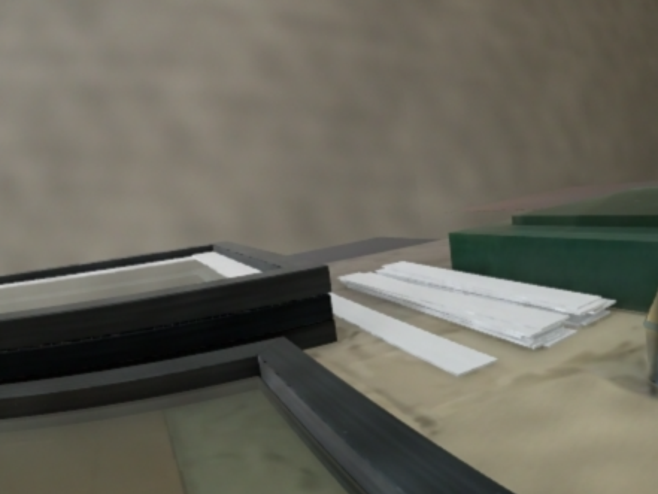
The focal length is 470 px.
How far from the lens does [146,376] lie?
0.23 meters

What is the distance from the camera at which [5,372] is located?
0.23 meters

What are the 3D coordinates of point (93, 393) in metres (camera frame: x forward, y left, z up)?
(0.217, 0.120, -0.078)

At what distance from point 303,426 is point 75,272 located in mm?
422

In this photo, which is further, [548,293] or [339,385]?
[548,293]

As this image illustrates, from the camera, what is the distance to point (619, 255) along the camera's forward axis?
273 millimetres

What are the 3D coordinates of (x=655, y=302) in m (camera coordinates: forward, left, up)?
(0.181, -0.150, -0.028)

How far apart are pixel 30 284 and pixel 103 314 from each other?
11.24 inches

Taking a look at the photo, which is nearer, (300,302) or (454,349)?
(454,349)

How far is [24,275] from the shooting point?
474mm

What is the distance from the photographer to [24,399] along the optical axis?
0.20 metres

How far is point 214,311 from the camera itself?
28.0 centimetres

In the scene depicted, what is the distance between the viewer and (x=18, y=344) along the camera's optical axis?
231mm

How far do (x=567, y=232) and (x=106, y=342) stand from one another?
1.093 feet

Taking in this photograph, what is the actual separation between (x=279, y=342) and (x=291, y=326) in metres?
0.03

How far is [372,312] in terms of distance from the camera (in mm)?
373

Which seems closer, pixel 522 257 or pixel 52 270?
pixel 522 257
